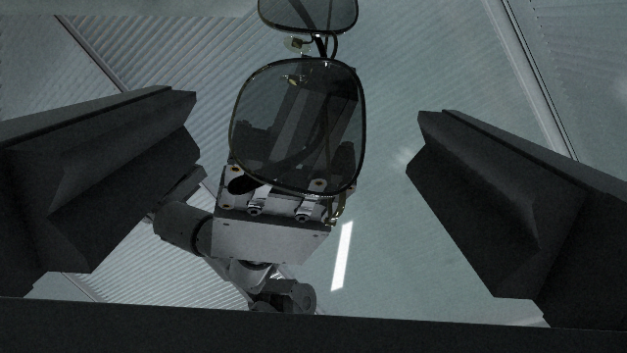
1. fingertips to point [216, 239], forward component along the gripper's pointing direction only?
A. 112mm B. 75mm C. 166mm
A.
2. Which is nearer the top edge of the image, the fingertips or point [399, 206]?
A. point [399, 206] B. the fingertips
B.
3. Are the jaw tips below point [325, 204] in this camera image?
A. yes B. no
B.
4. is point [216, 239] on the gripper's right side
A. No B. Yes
A.
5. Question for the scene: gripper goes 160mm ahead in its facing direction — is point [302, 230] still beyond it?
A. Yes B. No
B.
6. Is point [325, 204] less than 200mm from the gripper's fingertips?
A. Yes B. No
A.
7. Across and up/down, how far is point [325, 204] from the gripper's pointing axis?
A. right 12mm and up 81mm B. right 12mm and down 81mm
B.
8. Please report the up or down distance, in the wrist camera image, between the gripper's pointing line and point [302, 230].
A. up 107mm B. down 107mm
B.
